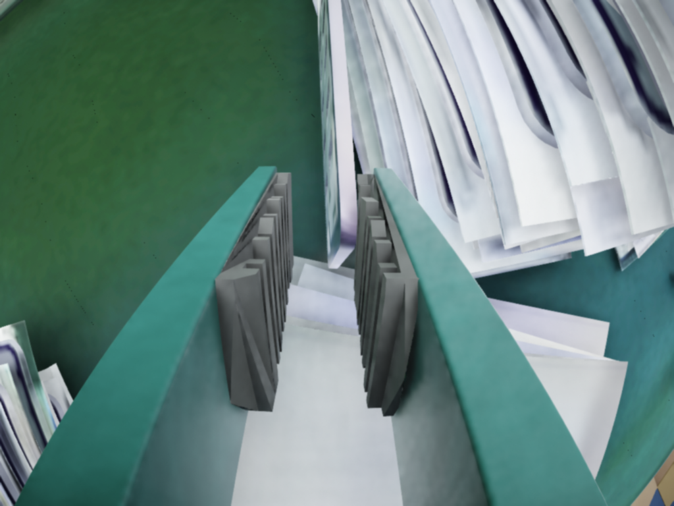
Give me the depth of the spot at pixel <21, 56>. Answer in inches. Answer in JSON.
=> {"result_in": 5.7}
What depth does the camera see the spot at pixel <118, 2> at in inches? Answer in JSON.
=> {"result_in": 6.0}
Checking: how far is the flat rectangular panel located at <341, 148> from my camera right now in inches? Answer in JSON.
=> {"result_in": 2.7}
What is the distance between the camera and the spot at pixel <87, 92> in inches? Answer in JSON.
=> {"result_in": 5.8}
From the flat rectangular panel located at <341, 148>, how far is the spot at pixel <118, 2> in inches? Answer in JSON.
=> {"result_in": 8.6}
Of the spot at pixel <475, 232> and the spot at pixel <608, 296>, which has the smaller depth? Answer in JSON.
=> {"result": "spot at pixel <475, 232>"}
